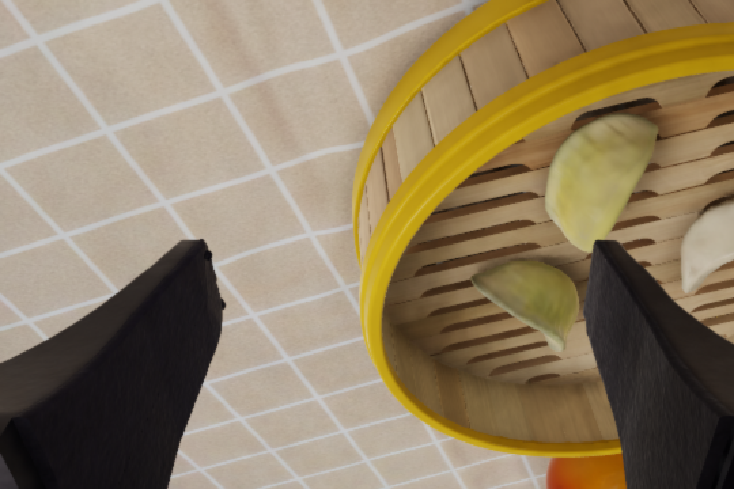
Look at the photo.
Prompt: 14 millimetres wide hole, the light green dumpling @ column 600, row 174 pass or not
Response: no

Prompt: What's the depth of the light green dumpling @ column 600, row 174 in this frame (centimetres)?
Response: Roughly 25.0 centimetres.

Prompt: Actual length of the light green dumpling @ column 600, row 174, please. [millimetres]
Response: Roughly 48 millimetres at its longest.

